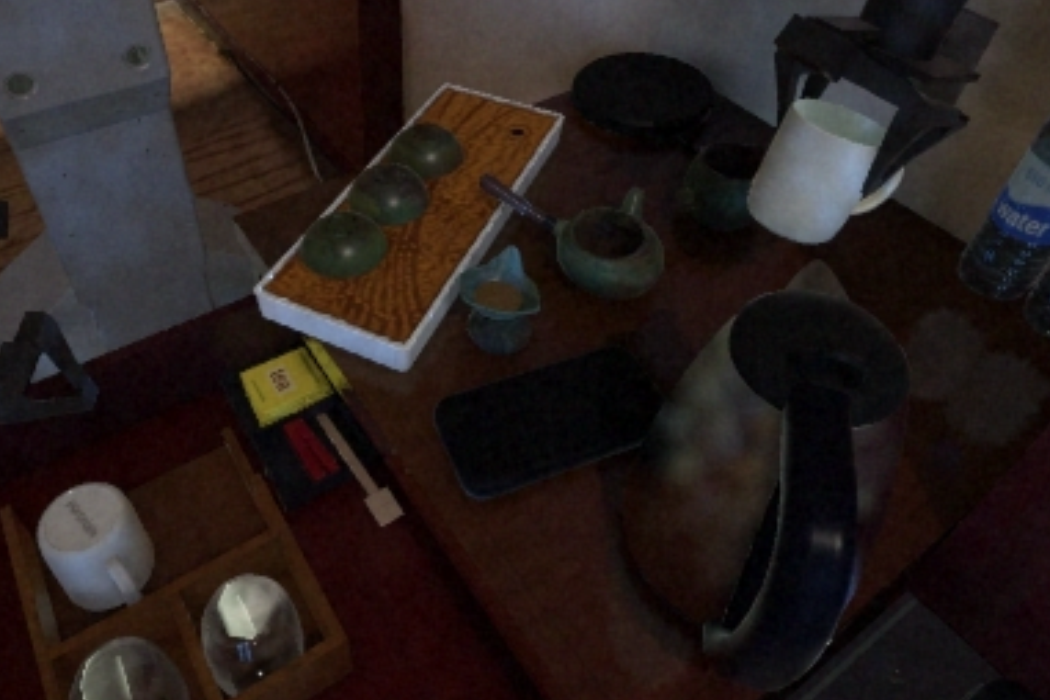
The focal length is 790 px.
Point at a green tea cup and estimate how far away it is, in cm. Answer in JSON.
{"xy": [436, 155], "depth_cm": 80.8}
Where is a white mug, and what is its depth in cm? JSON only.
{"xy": [819, 163], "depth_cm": 57.3}
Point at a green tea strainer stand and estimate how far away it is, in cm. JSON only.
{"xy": [491, 299], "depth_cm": 66.8}
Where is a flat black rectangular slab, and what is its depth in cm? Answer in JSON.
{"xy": [544, 412], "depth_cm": 61.1}
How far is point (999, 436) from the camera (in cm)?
62.7
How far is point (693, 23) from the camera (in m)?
0.993
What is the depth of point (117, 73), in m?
0.861
